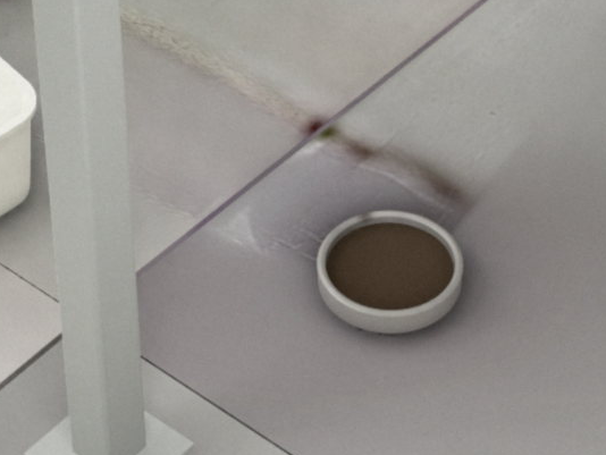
From the camera, how far is the point at x=605, y=236? Give it in m. Format: JSON

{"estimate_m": 1.40}

Give me the range from the camera to the point at x=454, y=274. Give it in m. Format: JSON

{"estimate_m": 1.36}

Tell me the distance between the camera and the point at x=395, y=428. Give it in m. Format: JSON

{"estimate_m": 1.31}

Camera-to-point at x=460, y=62 range? Give it in m. Format: JSON

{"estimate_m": 1.49}

what depth is the point at x=34, y=357 at
Give it in m. Format: JSON

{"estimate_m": 1.34}

At what distance from the camera does the point at x=519, y=150 appear? Give it in m. Format: JSON

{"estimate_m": 1.44}

How far away does the point at x=275, y=67 sit from the point where this was shot? Give it in m. Format: JSON

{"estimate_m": 1.48}

